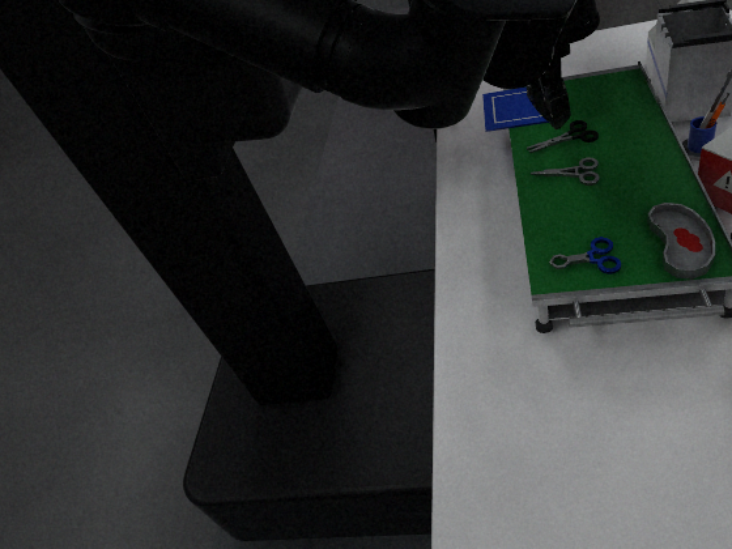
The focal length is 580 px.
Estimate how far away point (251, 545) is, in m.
1.427
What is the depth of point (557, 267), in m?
0.727
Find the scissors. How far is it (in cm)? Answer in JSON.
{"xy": [552, 140], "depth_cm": 91.7}
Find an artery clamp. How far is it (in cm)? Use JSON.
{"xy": [561, 170], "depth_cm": 86.1}
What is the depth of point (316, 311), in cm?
129.4
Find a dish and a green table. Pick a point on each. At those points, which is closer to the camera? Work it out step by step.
Dish: pixel (690, 254), depth ≈ 69.9 cm
Green table: pixel (624, 109), depth ≈ 94.7 cm
Comparison: 69.9 < 94.7
Closer: dish
